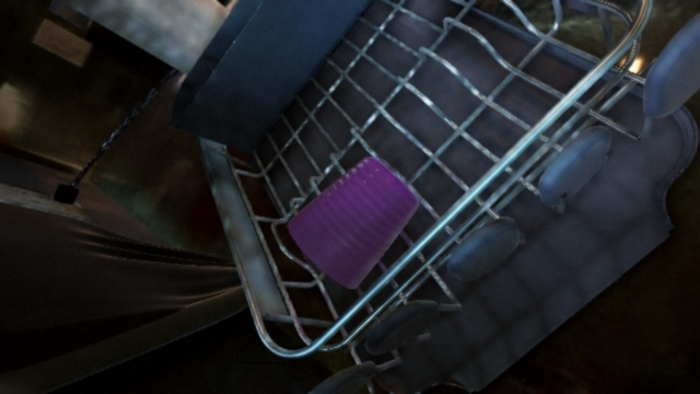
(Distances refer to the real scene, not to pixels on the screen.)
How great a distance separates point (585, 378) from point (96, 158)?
2.214ft

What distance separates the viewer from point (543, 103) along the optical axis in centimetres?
30.1

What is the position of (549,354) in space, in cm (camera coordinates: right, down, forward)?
(13.8, 10.9, 25.8)

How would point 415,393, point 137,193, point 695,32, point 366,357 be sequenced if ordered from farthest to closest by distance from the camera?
point 137,193
point 366,357
point 415,393
point 695,32

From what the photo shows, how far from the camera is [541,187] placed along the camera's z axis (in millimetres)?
174

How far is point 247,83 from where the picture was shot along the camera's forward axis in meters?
0.424

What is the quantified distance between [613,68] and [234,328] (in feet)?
1.250

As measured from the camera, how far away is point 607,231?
253 mm

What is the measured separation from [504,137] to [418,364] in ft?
0.657

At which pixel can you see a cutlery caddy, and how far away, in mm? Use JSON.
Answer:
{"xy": [249, 100], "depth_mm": 440}

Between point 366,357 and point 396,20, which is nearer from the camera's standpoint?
point 366,357

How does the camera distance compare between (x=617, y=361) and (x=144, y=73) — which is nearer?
(x=617, y=361)

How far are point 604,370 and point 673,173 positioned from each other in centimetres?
13.3

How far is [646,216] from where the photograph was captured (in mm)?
243

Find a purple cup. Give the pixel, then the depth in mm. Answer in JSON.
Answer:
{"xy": [382, 205], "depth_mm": 264}

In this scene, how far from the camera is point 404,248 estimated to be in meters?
0.337

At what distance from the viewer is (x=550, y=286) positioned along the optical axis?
10.35 inches

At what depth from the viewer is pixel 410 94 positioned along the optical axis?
0.382 meters

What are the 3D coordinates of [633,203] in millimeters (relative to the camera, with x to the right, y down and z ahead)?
(190, 4, 249)
